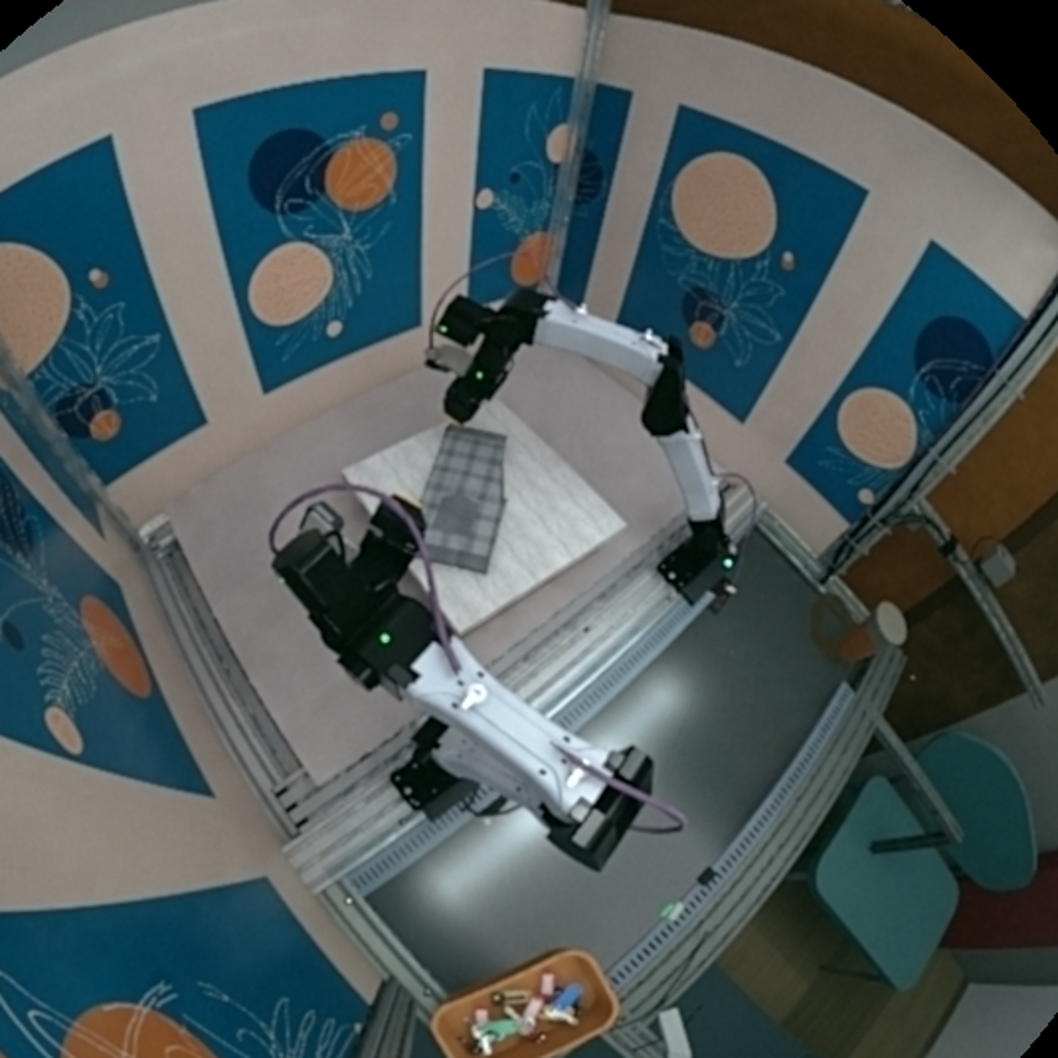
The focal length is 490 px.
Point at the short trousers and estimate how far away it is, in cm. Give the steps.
Position in the image: (469, 487)
Endpoints: (425, 486), (503, 508)
Span in pixels = √((503 - 425)² + (508 - 486)²) = 81 px
Physical span ≈ 14.2 cm
Depth = focal length · physical span / span in pixels = 490 · 14.2 / 81 = 85.9 cm
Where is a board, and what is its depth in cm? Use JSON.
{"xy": [534, 521], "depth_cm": 83.5}
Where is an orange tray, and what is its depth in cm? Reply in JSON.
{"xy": [517, 1009], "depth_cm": 54.5}
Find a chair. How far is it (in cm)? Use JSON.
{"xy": [847, 881], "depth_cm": 90.6}
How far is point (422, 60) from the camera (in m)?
0.50
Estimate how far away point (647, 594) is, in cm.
89.8
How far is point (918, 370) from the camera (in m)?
0.58
